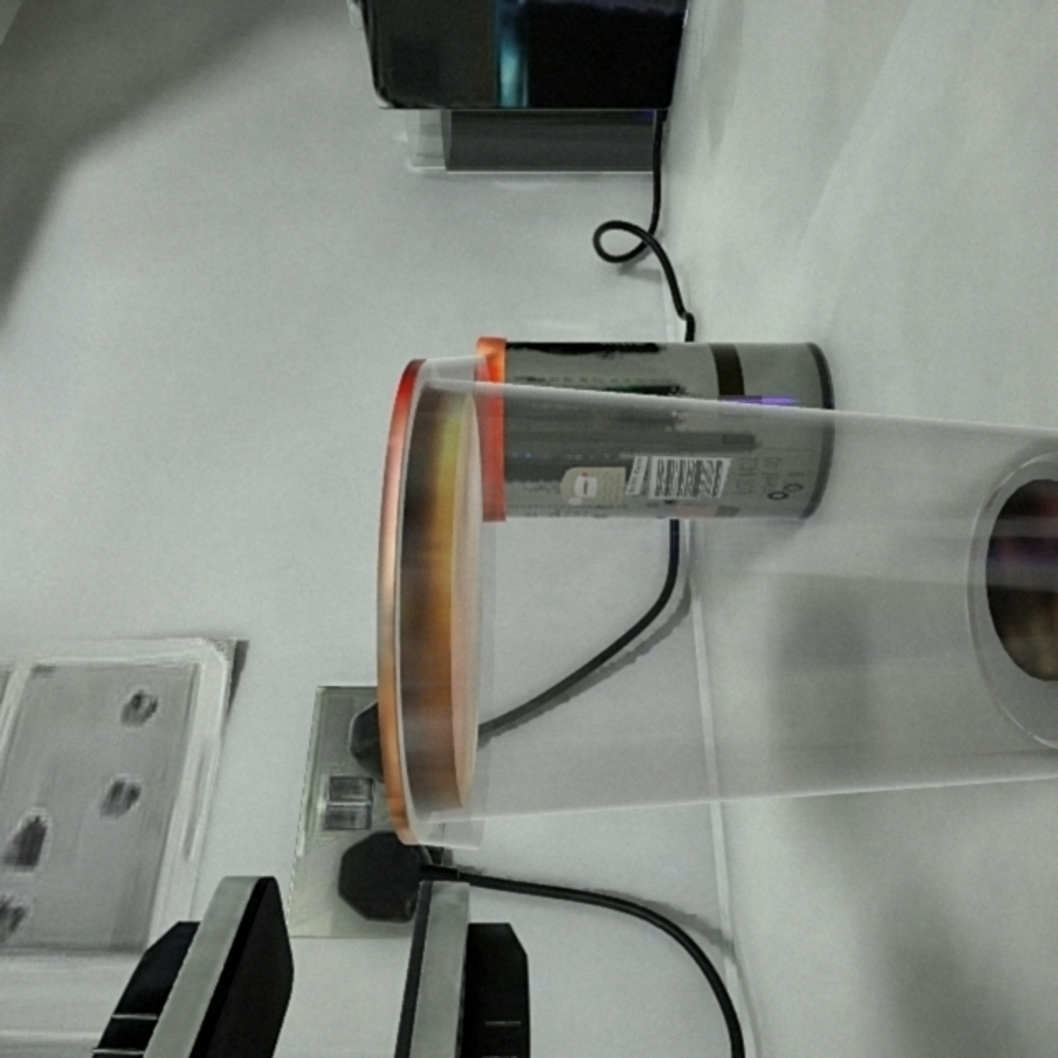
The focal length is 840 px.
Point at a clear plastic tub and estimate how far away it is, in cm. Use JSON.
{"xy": [701, 599], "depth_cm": 13.9}
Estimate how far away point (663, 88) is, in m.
0.669
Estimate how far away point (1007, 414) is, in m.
0.199
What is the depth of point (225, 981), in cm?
9.1
